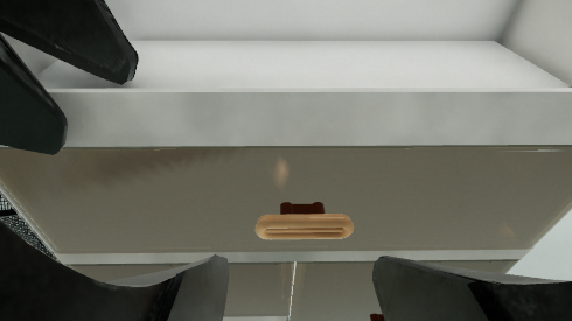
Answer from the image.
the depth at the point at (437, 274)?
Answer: 2.8 inches.
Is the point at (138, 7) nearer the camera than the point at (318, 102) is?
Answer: Nope.
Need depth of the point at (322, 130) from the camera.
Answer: 3.6 inches.
